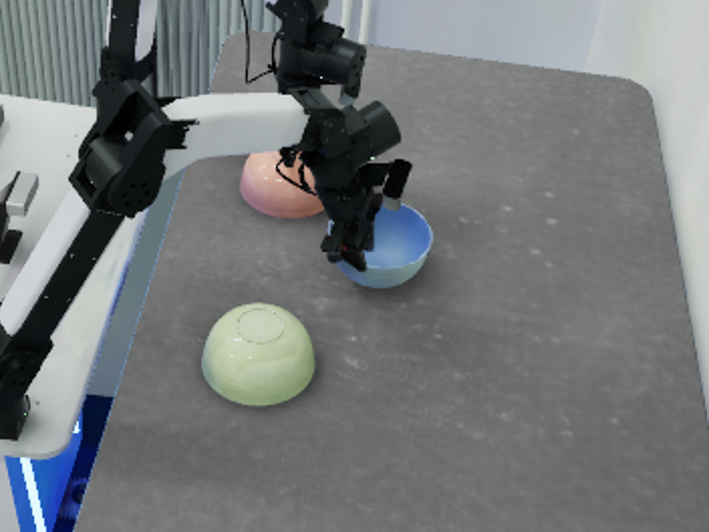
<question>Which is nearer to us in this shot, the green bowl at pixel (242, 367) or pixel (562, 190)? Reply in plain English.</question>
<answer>Of the green bowl at pixel (242, 367) and pixel (562, 190), the one in front from the camera's view is the green bowl at pixel (242, 367).</answer>
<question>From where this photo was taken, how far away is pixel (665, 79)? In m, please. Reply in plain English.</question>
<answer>The camera sees pixel (665, 79) at a depth of 2.03 m.</answer>
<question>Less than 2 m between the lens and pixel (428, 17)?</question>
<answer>Nope.</answer>
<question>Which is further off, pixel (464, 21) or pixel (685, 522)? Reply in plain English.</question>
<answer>Ranking pixel (464, 21) and pixel (685, 522) by depth, the farther comes out as pixel (464, 21).</answer>
